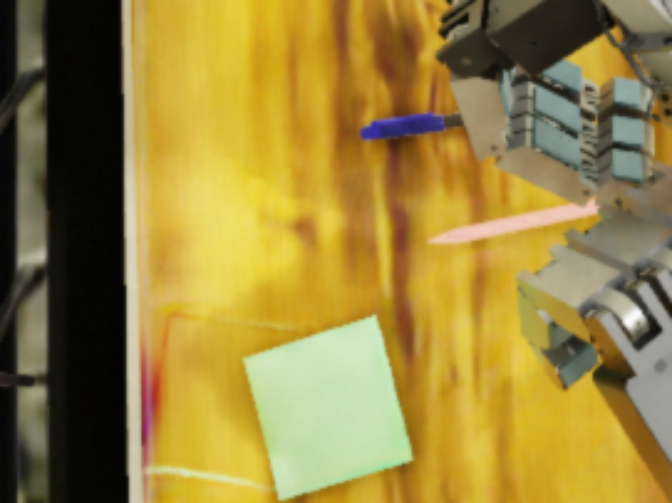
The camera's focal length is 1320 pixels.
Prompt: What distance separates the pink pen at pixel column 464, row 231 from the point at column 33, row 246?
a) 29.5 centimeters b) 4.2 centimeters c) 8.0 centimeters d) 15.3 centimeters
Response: a

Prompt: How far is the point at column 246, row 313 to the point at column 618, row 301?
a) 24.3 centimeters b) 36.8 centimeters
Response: b

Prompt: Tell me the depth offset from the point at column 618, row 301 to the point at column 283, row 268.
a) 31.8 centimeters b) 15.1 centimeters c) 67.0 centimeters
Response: a

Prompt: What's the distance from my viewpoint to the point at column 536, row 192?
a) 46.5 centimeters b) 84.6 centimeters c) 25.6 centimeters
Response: b

